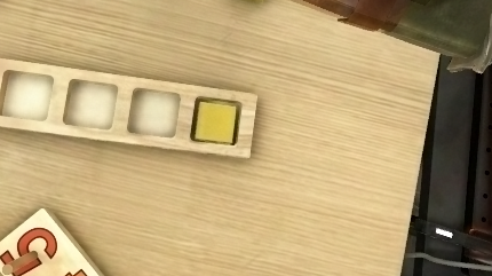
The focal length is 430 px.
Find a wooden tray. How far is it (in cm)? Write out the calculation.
Location: (128, 113)
Edges: (113, 141), (122, 75)
Apparent size = √((122 - 113)² + (141 - 75)²) = 67 px
Real size ≈ 5.4 cm
Depth = focal length · real size / apparent size = 430 · 5.4 / 67 = 34.7 cm
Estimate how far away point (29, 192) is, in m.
0.343
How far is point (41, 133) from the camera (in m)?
0.349
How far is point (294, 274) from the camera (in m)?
0.356
